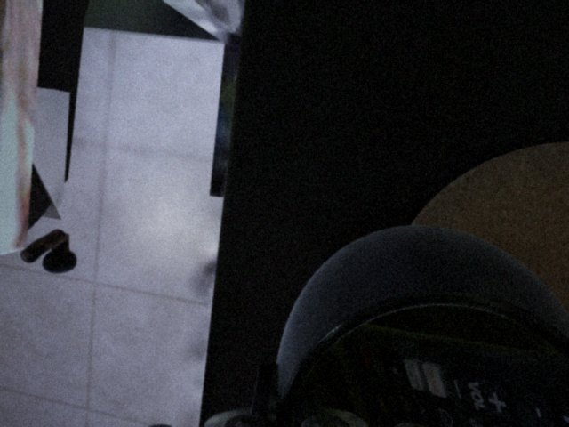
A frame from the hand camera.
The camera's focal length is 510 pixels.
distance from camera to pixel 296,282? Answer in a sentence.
From where the picture was taken, pixel 296,282 is about 28.5 cm away.

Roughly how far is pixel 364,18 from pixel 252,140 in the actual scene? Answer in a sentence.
From pixel 364,18 to pixel 252,140 it is 8.7 cm.

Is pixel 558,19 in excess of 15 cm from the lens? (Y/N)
Y

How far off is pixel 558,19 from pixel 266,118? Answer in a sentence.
As the crow flies, pixel 266,118 to pixel 558,19 is 15.2 cm.

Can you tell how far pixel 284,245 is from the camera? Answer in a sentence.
The z-distance from the camera to pixel 284,245 is 28.4 cm.

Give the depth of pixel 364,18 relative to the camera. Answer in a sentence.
Relative to the camera, pixel 364,18 sits at a depth of 26.3 cm.

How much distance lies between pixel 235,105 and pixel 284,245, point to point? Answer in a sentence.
The vector from pixel 235,105 to pixel 284,245 has a length of 8.3 cm.

